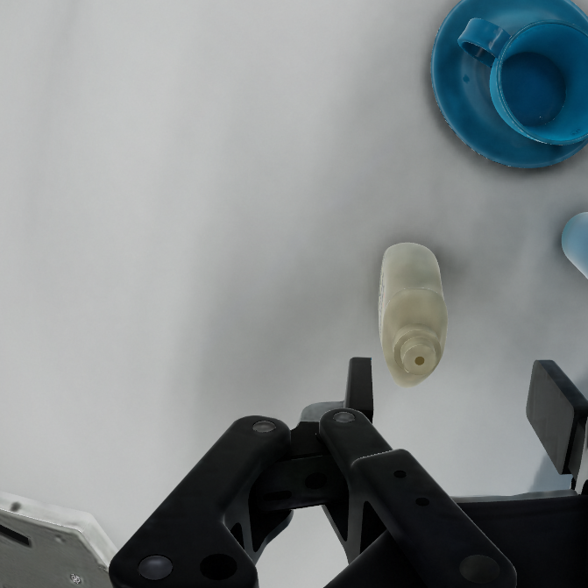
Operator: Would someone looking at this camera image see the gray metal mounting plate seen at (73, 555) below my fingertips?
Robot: yes
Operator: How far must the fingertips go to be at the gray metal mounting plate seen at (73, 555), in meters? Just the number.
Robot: 0.341
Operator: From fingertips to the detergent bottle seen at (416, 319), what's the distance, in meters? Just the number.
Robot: 0.042
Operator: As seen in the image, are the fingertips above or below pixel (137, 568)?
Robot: above
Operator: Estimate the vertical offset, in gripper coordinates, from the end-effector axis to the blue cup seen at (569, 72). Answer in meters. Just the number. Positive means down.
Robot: -0.117
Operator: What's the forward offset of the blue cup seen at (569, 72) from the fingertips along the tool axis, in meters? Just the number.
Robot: 0.102
